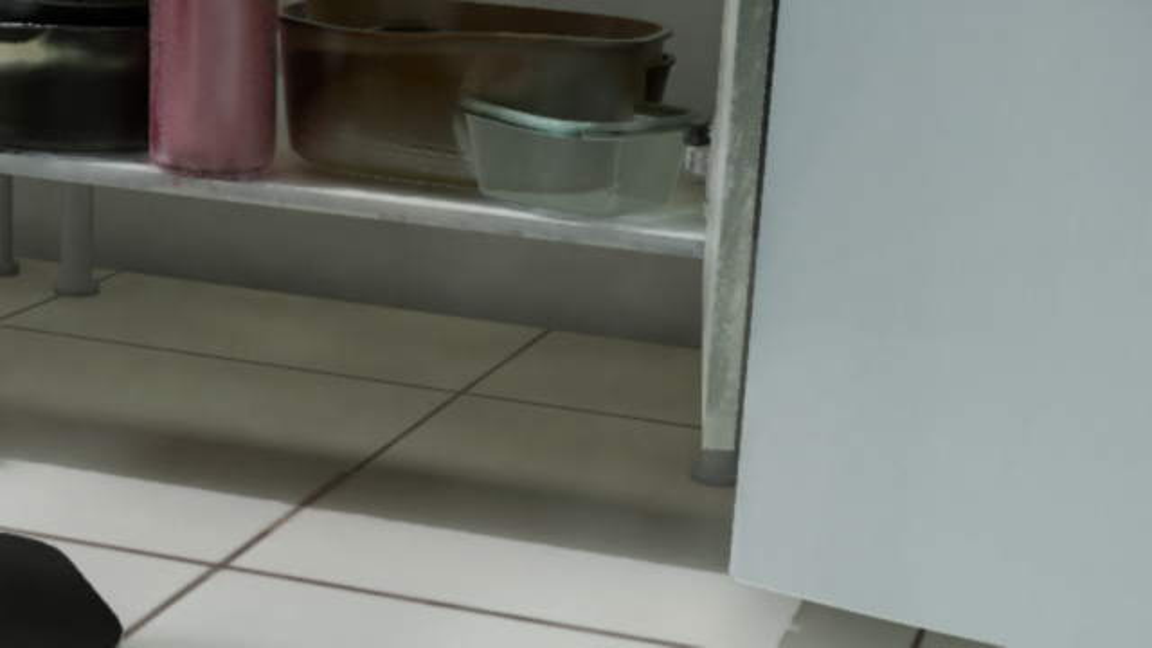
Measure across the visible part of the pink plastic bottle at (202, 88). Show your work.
Physical span: about 8.8 cm
Opposite edges: (149, 88), (276, 88)
Span in pixels = 276 - 149 = 127 px
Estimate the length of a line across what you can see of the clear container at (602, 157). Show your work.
Physical span: about 14.5 cm
Opposite edges: (473, 156), (683, 159)
Span in pixels = sqrt((683 - 473)^2 + (159 - 156)^2) = 210 px
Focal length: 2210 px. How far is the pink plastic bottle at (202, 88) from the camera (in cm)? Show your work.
Depth = focal length * physical span / span in pixels = 2210 * 8.8 / 127 = 153.1 cm
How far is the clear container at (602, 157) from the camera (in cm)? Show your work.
Depth = focal length * physical span / span in pixels = 2210 * 14.5 / 210 = 152.6 cm
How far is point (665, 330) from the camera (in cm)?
209.4
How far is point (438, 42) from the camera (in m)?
1.52
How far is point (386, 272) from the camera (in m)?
2.17
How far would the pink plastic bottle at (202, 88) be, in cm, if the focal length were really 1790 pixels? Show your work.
Depth = focal length * physical span / span in pixels = 1790 * 8.8 / 127 = 124.0 cm
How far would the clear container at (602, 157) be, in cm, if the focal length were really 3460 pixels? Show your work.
Depth = focal length * physical span / span in pixels = 3460 * 14.5 / 210 = 238.9 cm
